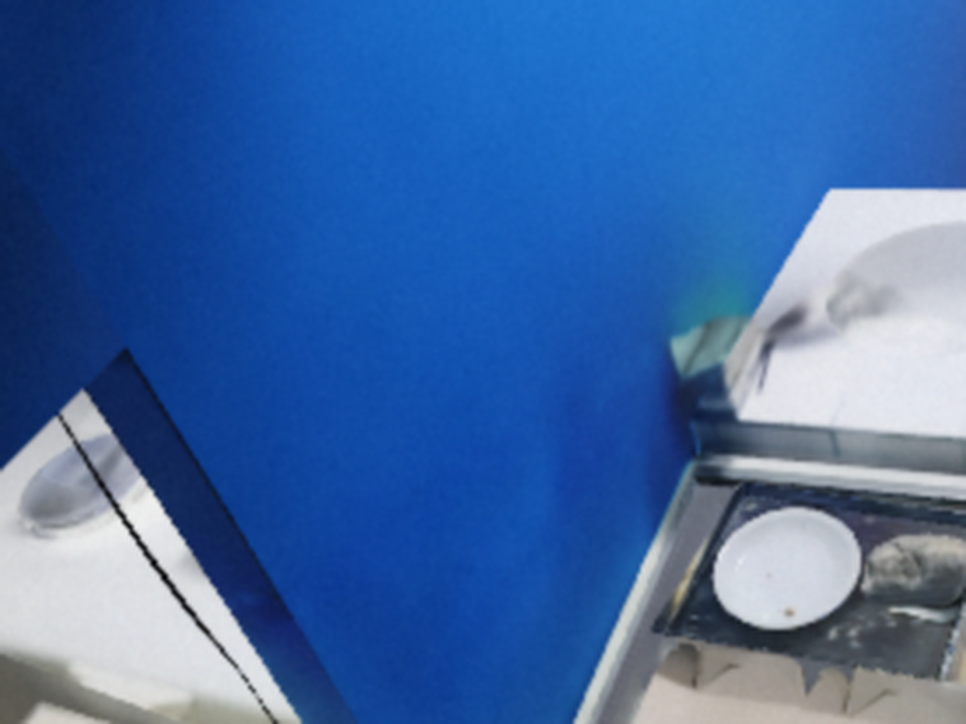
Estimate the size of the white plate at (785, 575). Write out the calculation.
Actual span ≈ 21.3 cm
Edges: (714, 568), (860, 568)
Apparent span = 860 - 714 = 146 px
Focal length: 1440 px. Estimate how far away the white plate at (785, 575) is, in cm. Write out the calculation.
Depth = focal length · actual span / apparent span = 1440 · 21.3 / 146 = 210.1 cm
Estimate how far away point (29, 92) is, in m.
1.176
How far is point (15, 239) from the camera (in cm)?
118.0
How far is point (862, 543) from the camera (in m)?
2.084
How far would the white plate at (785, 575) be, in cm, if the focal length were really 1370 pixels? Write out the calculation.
Depth = focal length · actual span / apparent span = 1370 · 21.3 / 146 = 199.9 cm
